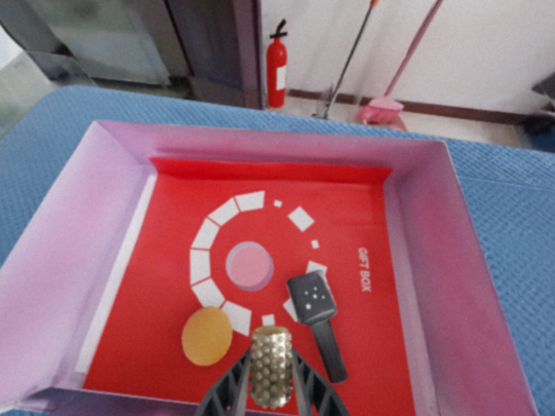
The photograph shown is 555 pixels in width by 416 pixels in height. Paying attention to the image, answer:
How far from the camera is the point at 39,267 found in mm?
141

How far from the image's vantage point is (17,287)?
12.9 centimetres

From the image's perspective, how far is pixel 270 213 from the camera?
0.21m

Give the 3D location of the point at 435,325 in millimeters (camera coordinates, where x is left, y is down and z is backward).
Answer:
(-131, 97, -166)

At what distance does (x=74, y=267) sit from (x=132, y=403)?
0.12 m

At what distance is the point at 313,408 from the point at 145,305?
165 mm

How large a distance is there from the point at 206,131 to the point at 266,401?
19.9 cm

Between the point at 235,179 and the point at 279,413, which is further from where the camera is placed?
the point at 235,179

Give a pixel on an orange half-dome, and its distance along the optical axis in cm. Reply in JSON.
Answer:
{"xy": [198, 339], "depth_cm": 15.0}

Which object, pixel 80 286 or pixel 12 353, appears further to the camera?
pixel 80 286

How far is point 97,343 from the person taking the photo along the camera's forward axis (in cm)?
16.1

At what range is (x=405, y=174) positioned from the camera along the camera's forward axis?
21.9cm

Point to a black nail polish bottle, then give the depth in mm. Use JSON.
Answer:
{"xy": [317, 313], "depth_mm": 158}

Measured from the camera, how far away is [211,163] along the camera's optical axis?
0.21 meters

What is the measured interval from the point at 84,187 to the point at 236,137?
146mm

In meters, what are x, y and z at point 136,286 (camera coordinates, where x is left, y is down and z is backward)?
(0.135, 0.074, -0.180)

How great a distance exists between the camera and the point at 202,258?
7.55 inches

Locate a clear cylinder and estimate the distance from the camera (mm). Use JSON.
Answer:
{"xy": [246, 263], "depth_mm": 158}

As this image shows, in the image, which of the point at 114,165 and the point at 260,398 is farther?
the point at 114,165

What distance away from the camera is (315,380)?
101mm

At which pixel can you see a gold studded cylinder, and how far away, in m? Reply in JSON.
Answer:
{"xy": [278, 345], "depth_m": 0.111}
